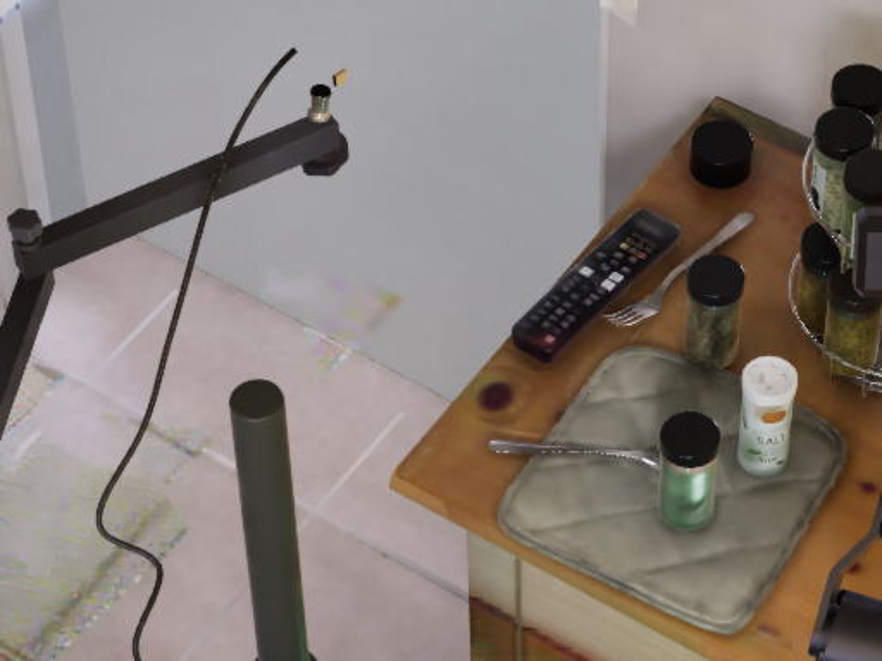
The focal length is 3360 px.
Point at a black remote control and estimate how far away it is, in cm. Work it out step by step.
Pixel: (612, 259)
Endpoints: (576, 265), (613, 303)
Size in pixels = sqrt((613 - 576)**2 + (303 - 265)**2) = 53 px
True size ~ 4.3 cm
Distance from the camera = focal length * true size / size in pixels = 3360 * 4.3 / 53 = 272.6 cm
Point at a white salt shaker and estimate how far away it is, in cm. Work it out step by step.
Pixel: (763, 391)
Endpoints: (741, 413), (792, 419)
Size in pixels = sqrt((792 - 741)**2 + (419 - 413)**2) = 51 px
True size ~ 3.9 cm
Distance from the camera = focal length * true size / size in pixels = 3360 * 3.9 / 51 = 256.9 cm
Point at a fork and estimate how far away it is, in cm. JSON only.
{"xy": [655, 302], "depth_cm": 266.5}
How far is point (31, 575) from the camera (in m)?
3.572
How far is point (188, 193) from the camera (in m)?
2.312
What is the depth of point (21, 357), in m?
2.245
